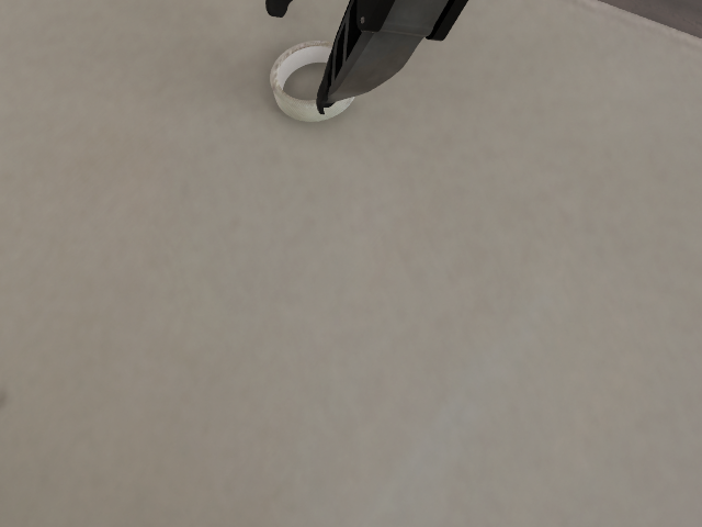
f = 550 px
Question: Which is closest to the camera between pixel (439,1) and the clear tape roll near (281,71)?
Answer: pixel (439,1)

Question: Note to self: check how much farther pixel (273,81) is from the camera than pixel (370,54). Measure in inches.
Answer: 2.9 inches

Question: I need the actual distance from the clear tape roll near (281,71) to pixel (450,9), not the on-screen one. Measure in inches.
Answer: 4.6 inches

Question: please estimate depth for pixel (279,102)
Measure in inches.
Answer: 11.3 inches

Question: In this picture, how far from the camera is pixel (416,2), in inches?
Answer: 7.7 inches

